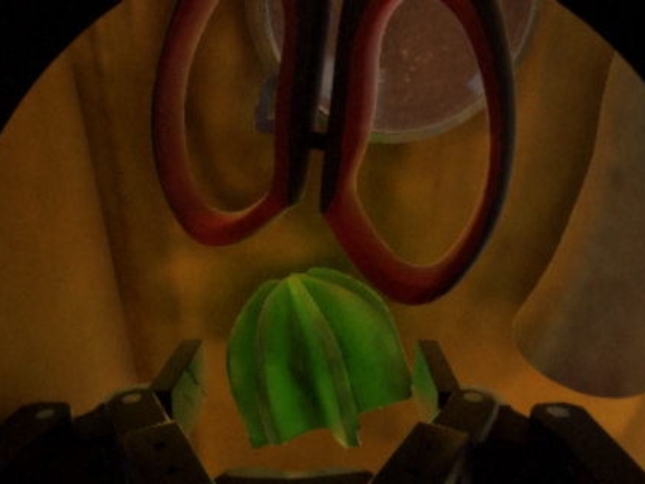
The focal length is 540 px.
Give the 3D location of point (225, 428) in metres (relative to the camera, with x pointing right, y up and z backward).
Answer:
(-0.042, -0.082, -0.240)

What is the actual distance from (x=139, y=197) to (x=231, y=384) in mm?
68

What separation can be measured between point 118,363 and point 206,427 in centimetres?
5.7

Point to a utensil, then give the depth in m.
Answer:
(168, 147), 0.145 m

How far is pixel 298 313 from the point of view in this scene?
6.69 inches

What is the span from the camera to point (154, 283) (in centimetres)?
19.7

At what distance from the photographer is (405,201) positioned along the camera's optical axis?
17.8cm

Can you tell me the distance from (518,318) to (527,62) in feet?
0.265

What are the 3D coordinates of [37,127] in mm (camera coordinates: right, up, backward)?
(-72, 29, -139)

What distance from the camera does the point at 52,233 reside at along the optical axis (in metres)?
0.149

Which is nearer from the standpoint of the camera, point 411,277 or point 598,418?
point 411,277

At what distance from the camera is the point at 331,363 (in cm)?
15.3

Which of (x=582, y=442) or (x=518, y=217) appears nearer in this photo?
(x=582, y=442)

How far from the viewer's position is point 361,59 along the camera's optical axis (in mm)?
116

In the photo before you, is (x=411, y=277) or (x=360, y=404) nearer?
(x=411, y=277)

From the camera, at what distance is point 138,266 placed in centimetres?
19.4

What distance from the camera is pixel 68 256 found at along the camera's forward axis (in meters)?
0.159

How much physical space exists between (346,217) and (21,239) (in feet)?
0.261

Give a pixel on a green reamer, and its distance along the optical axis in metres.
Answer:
(283, 380), 0.163 metres
